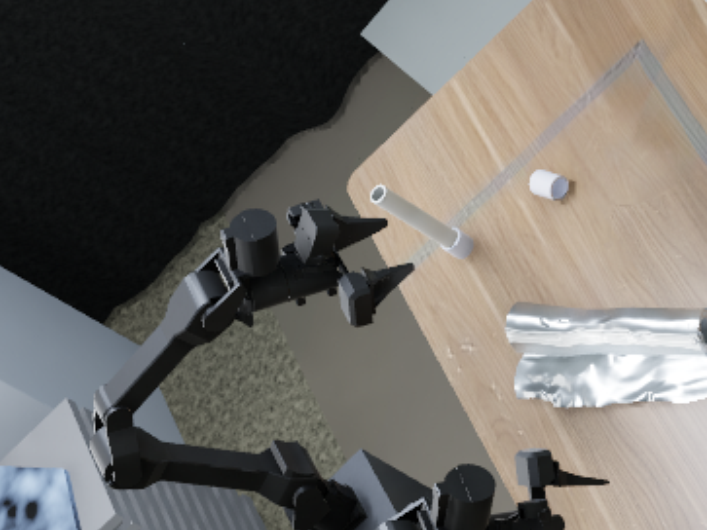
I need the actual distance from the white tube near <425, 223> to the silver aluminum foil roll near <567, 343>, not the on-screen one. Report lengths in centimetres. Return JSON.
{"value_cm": 29}

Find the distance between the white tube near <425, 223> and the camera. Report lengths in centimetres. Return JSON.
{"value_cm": 466}

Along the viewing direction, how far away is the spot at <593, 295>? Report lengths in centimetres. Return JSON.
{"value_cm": 455}

